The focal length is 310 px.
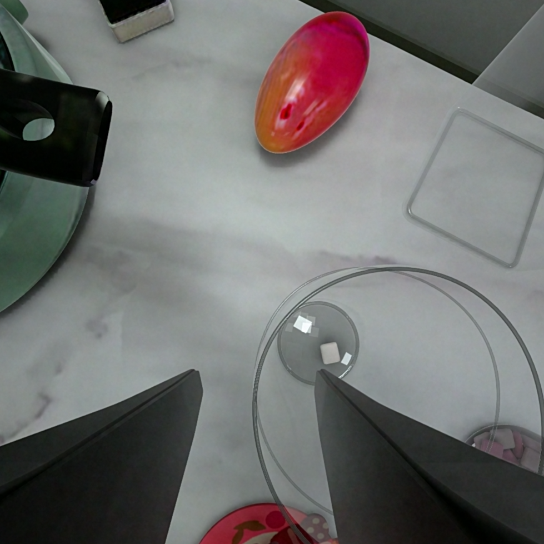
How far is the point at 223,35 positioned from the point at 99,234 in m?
0.201

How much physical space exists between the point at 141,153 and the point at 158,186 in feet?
0.105

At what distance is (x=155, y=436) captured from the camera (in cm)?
6.3

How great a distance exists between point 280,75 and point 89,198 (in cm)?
17.7

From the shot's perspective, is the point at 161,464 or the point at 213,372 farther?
the point at 213,372

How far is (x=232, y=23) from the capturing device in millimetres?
270

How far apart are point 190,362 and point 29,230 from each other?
0.463ft

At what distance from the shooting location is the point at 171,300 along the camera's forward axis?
0.245m

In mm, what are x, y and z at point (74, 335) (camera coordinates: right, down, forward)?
(-153, 49, 242)

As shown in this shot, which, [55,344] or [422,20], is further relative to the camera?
[422,20]

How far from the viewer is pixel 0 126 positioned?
9.0 cm

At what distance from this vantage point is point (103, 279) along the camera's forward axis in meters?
0.246

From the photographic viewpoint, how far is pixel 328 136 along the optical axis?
0.259 m

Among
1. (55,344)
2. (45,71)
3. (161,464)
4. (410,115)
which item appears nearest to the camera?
(161,464)

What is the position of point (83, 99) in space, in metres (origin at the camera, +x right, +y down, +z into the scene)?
(-0.053, -0.049, 0.087)

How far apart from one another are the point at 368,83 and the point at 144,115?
0.193 metres

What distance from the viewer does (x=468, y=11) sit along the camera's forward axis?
33.38 inches

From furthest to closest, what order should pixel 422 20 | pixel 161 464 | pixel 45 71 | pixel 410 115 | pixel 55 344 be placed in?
1. pixel 422 20
2. pixel 410 115
3. pixel 55 344
4. pixel 45 71
5. pixel 161 464

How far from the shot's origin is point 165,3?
0.832ft

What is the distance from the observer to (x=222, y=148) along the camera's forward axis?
0.258 meters

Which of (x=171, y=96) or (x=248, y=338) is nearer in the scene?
(x=248, y=338)

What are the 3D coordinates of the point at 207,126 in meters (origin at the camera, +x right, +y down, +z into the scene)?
(-0.054, -0.123, 0.260)

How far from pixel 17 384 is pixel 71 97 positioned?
0.799 ft
